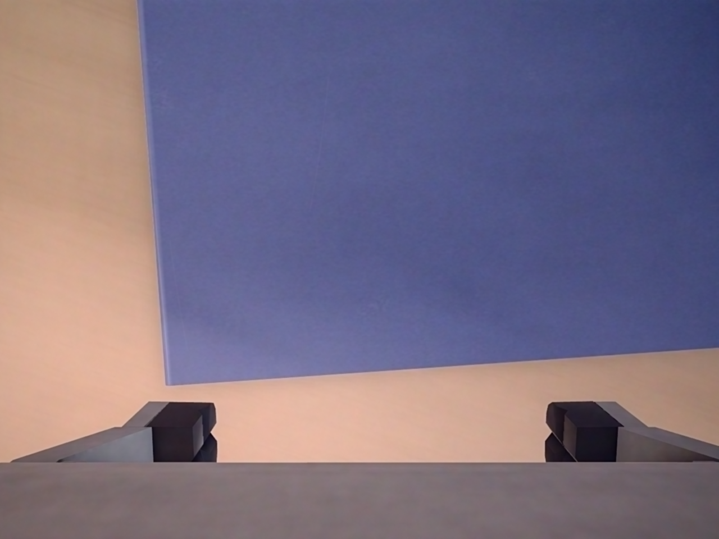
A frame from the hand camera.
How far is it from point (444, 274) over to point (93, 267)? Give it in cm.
Around 13.7 centimetres.

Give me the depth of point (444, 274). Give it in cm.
It's about 17.5 centimetres away.

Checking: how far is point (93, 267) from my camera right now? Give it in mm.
212 millimetres.

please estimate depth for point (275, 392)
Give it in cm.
It's 21.4 centimetres away.

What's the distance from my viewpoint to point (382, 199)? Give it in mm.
It's roughly 173 millimetres from the lens.

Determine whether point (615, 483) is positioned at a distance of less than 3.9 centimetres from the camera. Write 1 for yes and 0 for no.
0

